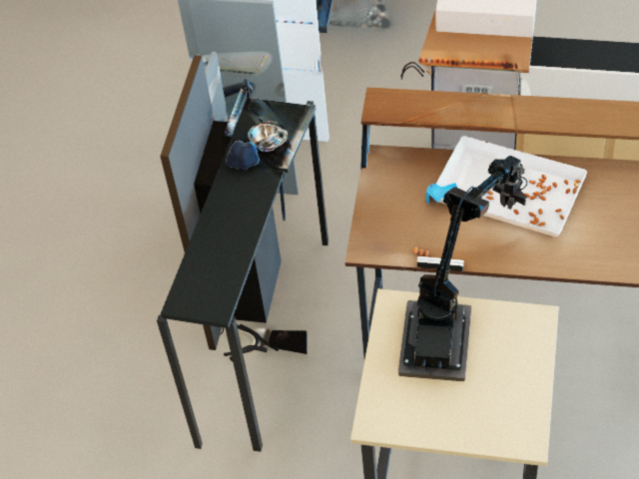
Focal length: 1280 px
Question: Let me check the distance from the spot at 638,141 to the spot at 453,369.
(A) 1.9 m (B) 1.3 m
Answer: B

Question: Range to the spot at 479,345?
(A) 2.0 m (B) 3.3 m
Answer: B

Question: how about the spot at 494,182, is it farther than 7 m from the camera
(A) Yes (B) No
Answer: B

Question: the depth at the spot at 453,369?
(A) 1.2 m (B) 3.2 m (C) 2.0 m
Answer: B

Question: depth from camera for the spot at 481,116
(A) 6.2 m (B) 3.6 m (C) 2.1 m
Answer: B

